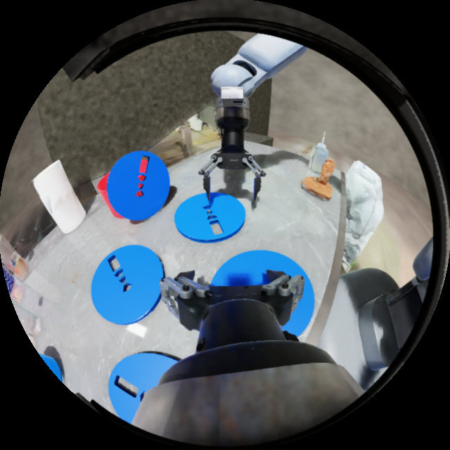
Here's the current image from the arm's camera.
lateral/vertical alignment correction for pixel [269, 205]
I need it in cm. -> right 11.7 centimeters; up 12.0 centimeters
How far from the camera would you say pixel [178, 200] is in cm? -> roughly 44.4 centimeters
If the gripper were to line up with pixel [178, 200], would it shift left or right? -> left
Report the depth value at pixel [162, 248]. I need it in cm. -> roughly 32.0 centimeters
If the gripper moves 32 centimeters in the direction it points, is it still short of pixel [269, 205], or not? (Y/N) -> N
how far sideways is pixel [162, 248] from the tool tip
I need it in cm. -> left 14.5 centimeters
